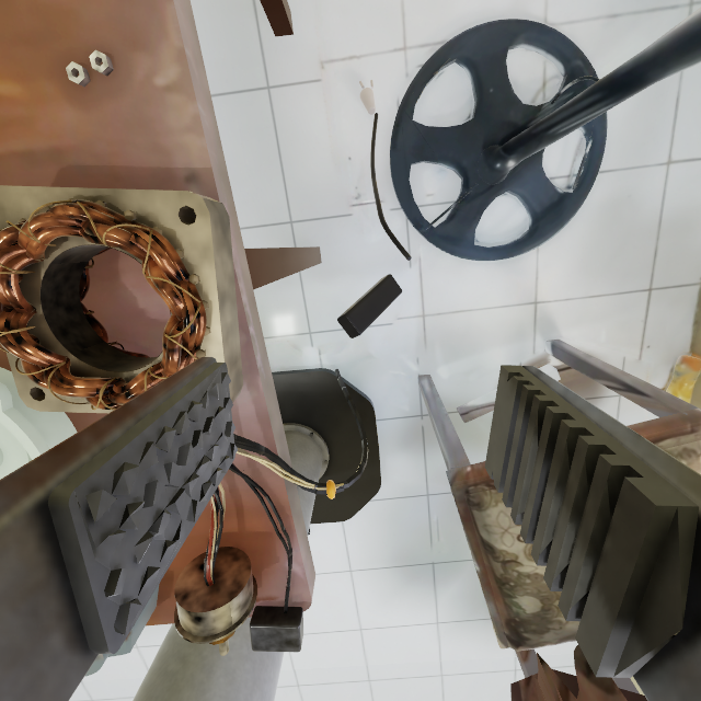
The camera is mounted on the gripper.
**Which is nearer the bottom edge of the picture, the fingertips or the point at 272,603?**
the point at 272,603

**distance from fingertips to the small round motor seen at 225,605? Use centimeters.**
18.8 cm

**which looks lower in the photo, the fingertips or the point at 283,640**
the point at 283,640

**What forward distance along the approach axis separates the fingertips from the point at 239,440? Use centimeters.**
8.8 cm

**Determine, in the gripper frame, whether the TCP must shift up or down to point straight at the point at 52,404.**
down

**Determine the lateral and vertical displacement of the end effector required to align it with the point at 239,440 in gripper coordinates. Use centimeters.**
left: 6.5 cm and down: 6.3 cm

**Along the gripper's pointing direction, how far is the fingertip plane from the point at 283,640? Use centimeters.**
9.5 cm

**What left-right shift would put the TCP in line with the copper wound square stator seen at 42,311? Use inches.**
left: 5.4 in

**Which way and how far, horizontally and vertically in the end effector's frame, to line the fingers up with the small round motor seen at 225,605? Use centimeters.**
left: 7.7 cm and down: 15.5 cm

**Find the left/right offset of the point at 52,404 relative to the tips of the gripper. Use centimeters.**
left: 14.4 cm

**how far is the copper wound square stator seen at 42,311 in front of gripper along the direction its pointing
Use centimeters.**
7.7 cm

